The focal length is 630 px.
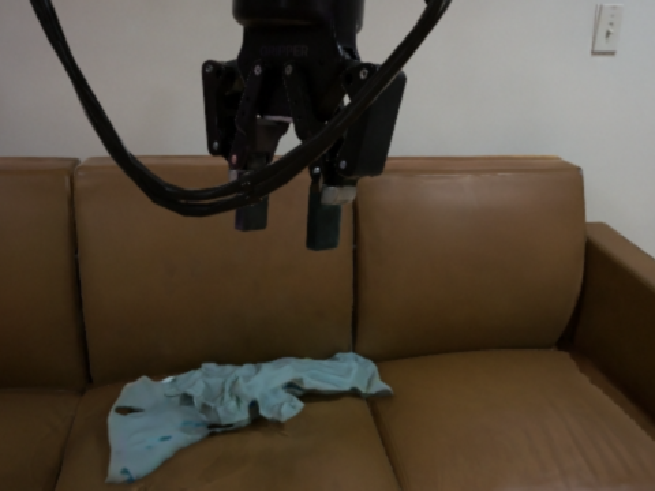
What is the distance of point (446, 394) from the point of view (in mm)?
1323

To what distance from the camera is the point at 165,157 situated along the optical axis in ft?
4.755

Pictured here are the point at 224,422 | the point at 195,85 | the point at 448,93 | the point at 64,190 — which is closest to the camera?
the point at 224,422

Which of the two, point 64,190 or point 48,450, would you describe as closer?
point 48,450

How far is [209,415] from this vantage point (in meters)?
1.166

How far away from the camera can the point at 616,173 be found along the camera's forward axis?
1681 millimetres

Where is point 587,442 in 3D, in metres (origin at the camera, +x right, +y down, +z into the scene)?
(0.495, 0.376, 1.176)

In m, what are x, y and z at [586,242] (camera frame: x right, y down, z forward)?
(0.637, -0.008, 1.521)

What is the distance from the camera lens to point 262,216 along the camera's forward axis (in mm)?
406

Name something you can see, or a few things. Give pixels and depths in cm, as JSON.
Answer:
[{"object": "teal shirt", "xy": [139, 453], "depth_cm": 111.9}]

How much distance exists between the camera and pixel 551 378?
1403mm

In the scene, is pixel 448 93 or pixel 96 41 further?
pixel 448 93

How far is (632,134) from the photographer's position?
163.7 cm

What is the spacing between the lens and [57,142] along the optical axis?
55.97 inches

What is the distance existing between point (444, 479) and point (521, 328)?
0.538 metres

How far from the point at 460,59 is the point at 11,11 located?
0.960 metres

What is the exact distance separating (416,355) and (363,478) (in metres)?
0.443

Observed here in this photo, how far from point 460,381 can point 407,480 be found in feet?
1.054
